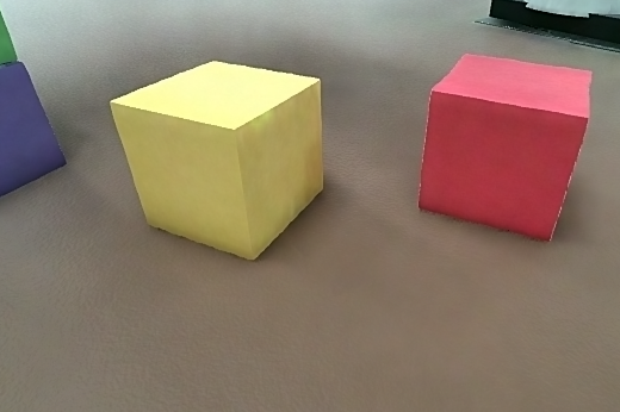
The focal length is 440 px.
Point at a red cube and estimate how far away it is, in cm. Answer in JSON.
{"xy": [532, 137], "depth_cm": 17.0}
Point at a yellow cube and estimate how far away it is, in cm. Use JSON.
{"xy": [241, 130], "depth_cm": 15.1}
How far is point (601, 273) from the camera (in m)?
0.176
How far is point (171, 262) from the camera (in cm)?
18.1
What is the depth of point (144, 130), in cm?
16.7
